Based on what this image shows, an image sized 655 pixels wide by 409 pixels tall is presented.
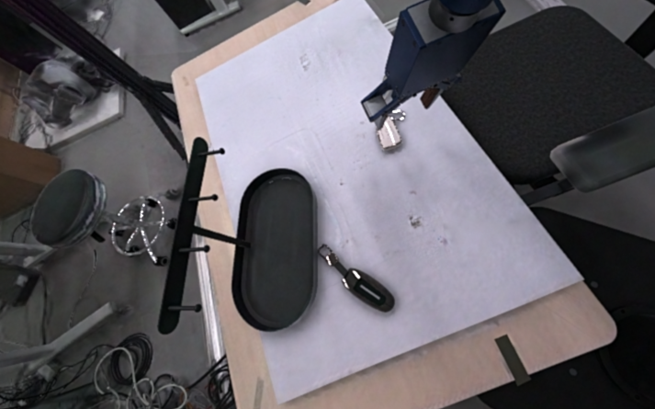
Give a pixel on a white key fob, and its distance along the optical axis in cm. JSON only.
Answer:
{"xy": [394, 139], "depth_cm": 45.2}

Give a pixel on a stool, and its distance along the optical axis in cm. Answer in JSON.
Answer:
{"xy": [60, 224], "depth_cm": 88.8}

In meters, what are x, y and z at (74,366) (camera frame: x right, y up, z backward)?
(-1.282, -0.823, -1.221)

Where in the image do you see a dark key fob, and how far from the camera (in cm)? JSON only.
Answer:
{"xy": [385, 303], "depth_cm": 36.9}

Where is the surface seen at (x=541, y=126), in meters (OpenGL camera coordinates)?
(0.555, 0.202, -0.595)

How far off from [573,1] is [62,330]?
3178 millimetres

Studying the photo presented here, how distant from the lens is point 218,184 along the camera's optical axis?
0.57 meters

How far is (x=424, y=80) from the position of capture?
257 millimetres

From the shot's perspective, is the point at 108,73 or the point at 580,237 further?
the point at 108,73

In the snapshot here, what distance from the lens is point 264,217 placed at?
0.48 meters

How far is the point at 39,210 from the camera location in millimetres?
941

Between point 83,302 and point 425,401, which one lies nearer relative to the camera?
point 425,401

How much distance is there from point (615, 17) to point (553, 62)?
3.231 feet

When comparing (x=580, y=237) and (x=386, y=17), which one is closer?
(x=580, y=237)

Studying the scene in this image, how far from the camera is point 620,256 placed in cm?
51.7

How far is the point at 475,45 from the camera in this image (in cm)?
23.0

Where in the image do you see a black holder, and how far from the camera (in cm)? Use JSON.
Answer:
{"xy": [270, 304], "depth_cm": 42.8}

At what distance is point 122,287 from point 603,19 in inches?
109.02

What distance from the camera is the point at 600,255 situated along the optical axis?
527 millimetres

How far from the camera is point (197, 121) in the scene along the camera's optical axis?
64.9 centimetres

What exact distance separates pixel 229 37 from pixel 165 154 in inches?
38.23
